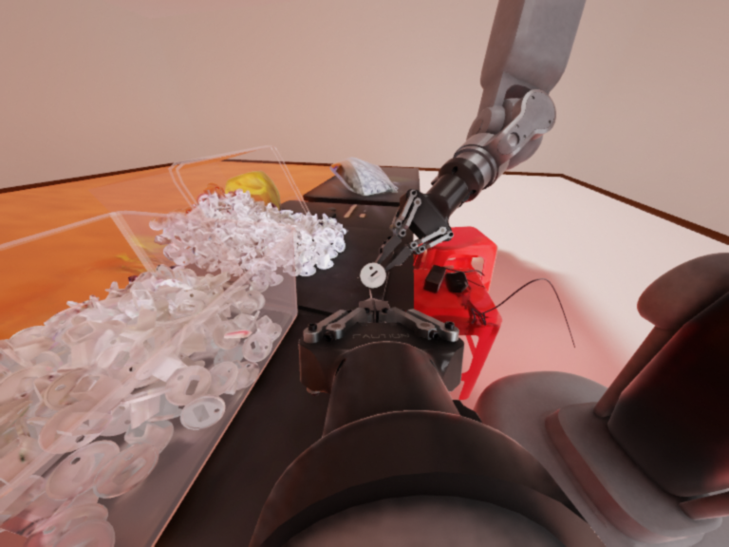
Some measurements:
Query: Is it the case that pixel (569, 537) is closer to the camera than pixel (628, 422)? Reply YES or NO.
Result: YES
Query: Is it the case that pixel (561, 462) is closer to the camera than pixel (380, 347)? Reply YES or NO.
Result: NO
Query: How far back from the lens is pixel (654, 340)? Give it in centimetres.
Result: 37.7
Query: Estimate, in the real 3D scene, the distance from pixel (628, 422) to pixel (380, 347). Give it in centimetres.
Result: 71.0
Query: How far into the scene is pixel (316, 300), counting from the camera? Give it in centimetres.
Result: 34.3
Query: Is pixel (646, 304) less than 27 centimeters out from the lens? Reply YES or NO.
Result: NO
